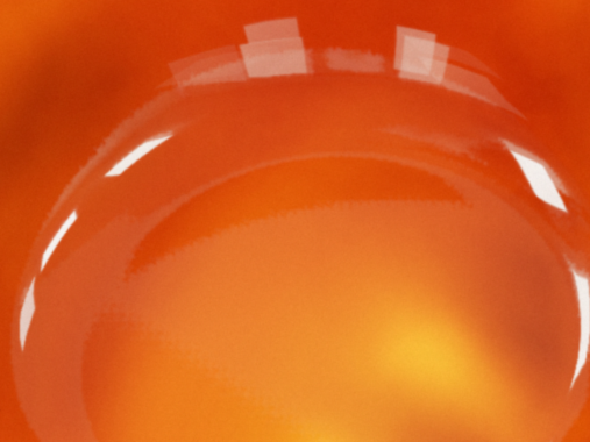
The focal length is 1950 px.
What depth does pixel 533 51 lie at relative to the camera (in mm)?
337

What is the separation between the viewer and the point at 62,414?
0.321m

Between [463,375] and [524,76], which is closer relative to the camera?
[463,375]

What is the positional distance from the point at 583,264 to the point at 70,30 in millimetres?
98

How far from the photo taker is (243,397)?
32.0cm

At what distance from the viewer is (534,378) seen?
1.030 ft

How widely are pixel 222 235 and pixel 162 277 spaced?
0.044 ft

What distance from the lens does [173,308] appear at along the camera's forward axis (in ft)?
1.095

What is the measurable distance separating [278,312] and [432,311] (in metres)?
0.026

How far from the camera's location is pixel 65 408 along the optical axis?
32.2cm

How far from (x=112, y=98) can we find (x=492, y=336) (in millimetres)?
82

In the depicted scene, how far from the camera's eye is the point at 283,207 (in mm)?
345

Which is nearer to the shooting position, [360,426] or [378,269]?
[360,426]

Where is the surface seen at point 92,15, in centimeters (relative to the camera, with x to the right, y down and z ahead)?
(-3.6, -3.6, 34.2)

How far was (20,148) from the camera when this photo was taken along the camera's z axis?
339 mm

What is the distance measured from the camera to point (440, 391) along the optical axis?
315 millimetres

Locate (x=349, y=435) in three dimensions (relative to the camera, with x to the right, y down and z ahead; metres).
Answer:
(0.009, 0.034, 0.312)

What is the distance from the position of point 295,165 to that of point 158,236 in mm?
28

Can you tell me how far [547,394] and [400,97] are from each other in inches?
2.67

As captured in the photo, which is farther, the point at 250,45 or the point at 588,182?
the point at 250,45

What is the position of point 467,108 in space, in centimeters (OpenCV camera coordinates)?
(3.1, -2.0, 34.7)
